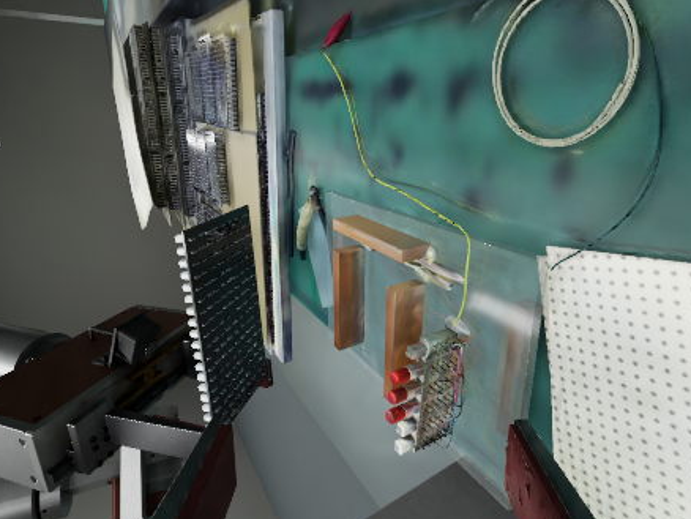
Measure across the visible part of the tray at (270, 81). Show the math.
True span ≈ 52.6 cm
Edges: (267, 11), (278, 357)
Span in the image = √((278 − 267)² + (357 − 11)²) = 346 px
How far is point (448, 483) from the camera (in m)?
0.50
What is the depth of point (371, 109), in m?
0.39
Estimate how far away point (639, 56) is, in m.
0.19
